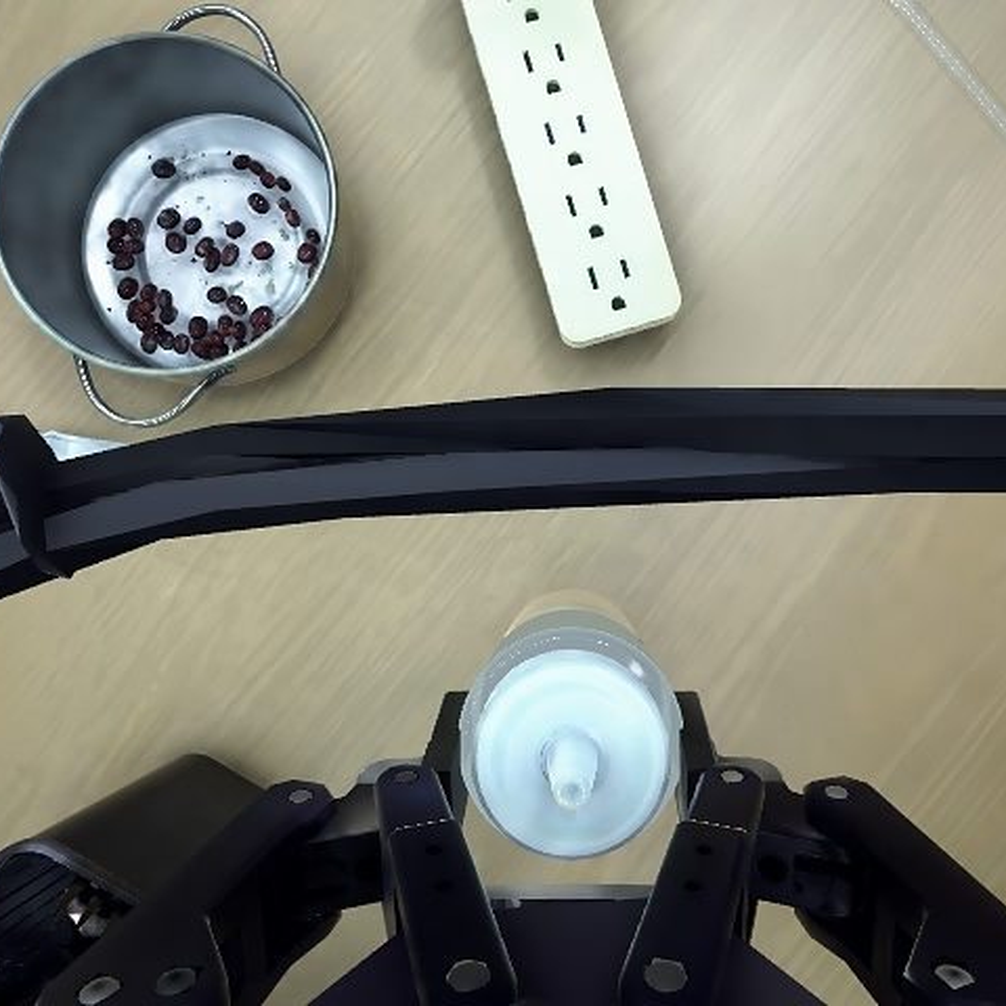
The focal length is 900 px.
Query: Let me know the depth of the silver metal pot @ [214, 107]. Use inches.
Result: ~14.1 inches.
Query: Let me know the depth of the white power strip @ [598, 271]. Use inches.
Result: ~13.5 inches.
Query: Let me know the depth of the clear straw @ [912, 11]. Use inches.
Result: ~14.3 inches.
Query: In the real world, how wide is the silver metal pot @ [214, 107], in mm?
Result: ~126 millimetres.
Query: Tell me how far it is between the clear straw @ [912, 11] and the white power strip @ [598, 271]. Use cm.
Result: ~17.0 centimetres.
